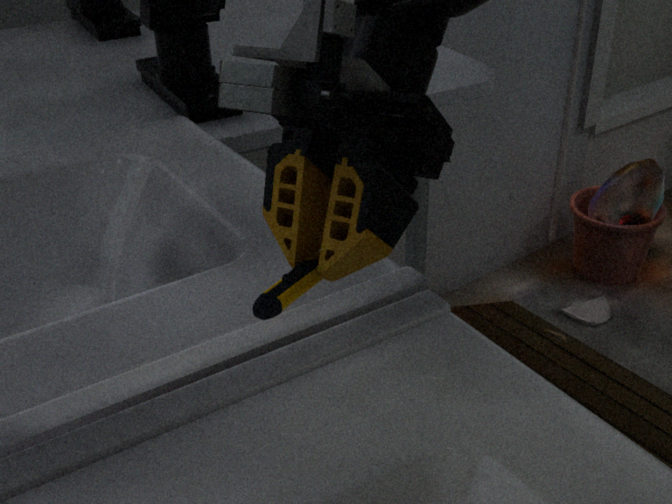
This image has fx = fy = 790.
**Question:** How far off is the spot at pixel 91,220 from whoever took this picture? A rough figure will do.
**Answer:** Around 0.73 metres.

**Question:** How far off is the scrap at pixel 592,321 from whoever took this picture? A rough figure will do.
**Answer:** Around 2.28 metres.

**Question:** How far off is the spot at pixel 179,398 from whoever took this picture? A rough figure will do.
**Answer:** Around 0.43 metres.

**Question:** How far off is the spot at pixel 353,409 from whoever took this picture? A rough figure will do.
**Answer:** Around 0.42 metres.

